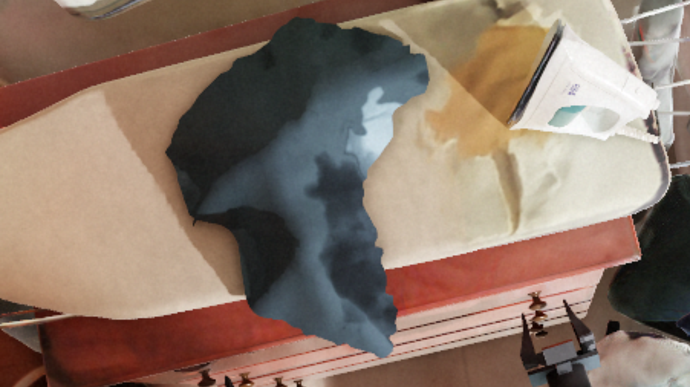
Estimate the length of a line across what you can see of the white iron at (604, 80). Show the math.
True span ≈ 13.0 cm
Opposite edges: (528, 73), (648, 85)
Span in the image = √((648 - 528)² + (85 - 73)²) = 121 px
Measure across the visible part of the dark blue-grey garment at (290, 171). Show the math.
True span ≈ 37.2 cm
Opposite edges: (271, 317), (310, 18)
Span in the image = √((310 - 271)² + (317 - 18)²) = 302 px
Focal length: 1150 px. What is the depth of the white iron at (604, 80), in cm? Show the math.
Depth = focal length · true span / span in the image = 1150 · 13.0 / 121 = 123.6 cm
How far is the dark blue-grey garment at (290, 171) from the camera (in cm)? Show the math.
Depth = focal length · true span / span in the image = 1150 · 37.2 / 302 = 141.7 cm
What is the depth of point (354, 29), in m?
1.421
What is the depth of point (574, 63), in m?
1.171
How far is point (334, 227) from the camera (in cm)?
135.0
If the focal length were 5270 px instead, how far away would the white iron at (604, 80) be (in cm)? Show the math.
Depth = focal length · true span / span in the image = 5270 · 13.0 / 121 = 566.2 cm
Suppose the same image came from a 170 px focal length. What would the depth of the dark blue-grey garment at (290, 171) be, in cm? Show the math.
Depth = focal length · true span / span in the image = 170 · 37.2 / 302 = 20.9 cm
